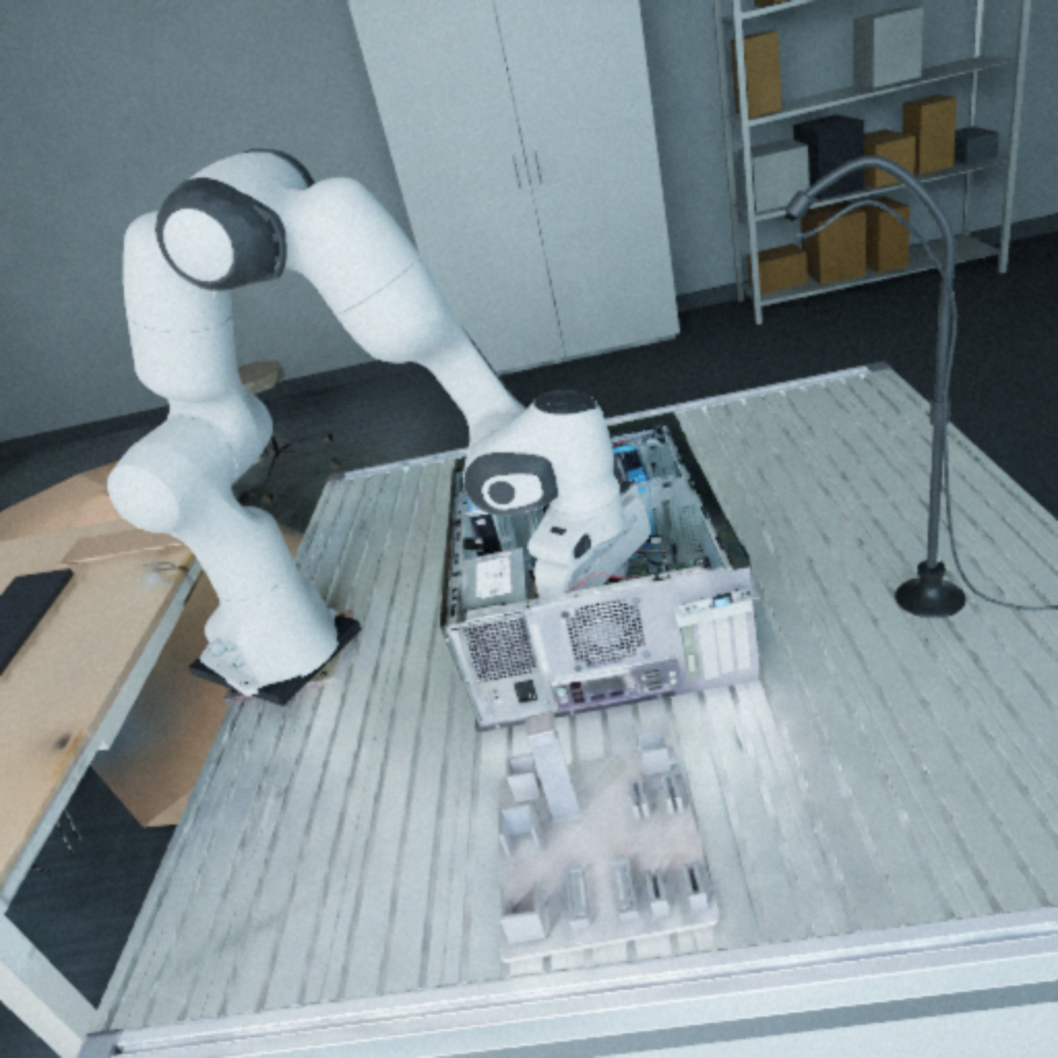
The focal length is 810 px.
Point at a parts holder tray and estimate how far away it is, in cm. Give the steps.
Position in the image: (581, 866)
Endpoints: (498, 842), (689, 808)
Apparent size = sqrt((689 - 498)^2 + (842 - 808)^2) = 194 px
True size ≈ 20.2 cm
Distance from the camera = focal length * true size / apparent size = 810 * 20.2 / 194 = 84.3 cm
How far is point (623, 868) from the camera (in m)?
0.799
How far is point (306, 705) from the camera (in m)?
1.137
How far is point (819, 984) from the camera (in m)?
0.687
